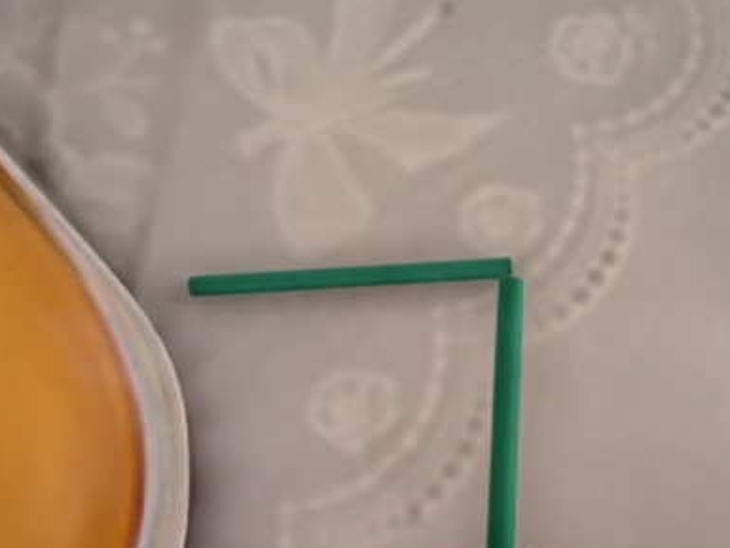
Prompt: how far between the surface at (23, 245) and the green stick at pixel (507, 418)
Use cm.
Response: 10.5

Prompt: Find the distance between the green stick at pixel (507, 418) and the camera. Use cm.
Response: 15.8

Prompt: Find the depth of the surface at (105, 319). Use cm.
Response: 19.5

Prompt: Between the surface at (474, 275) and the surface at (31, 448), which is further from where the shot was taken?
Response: surface at (474, 275)

